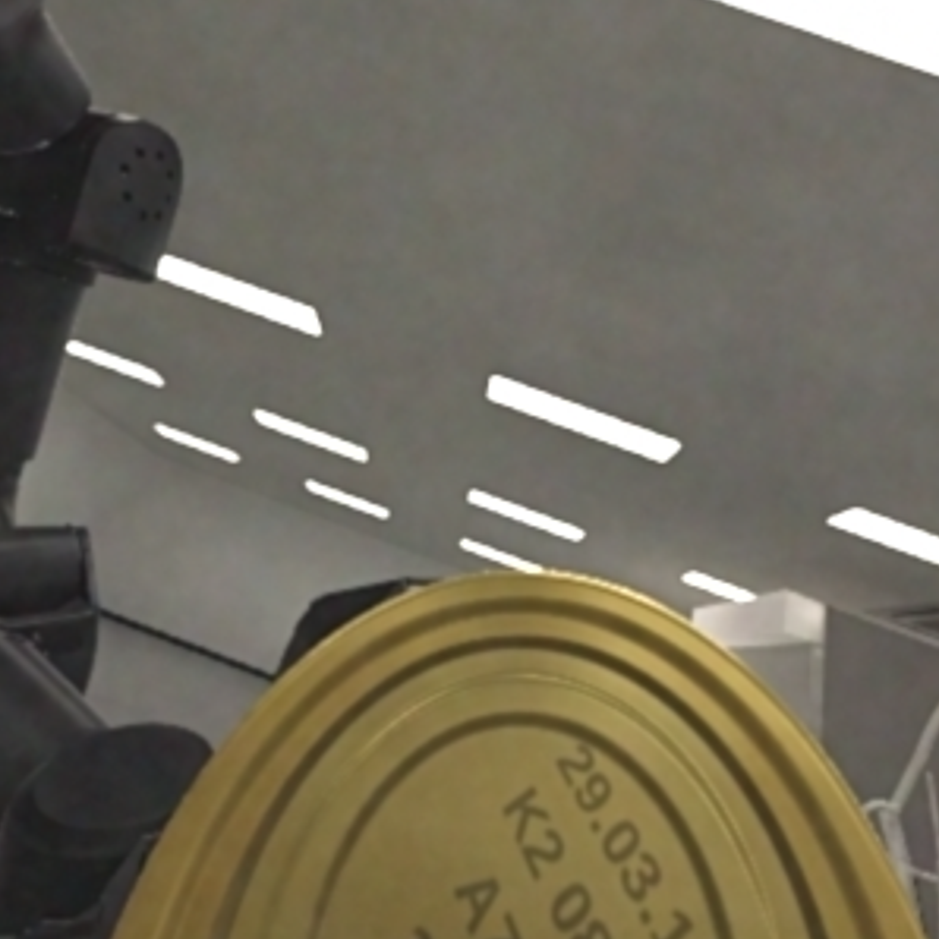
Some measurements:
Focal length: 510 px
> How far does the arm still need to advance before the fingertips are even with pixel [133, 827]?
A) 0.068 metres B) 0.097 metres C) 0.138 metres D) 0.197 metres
C)
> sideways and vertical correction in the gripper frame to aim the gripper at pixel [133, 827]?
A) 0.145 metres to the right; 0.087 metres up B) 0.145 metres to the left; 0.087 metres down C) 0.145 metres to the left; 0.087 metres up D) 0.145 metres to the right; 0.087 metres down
B)
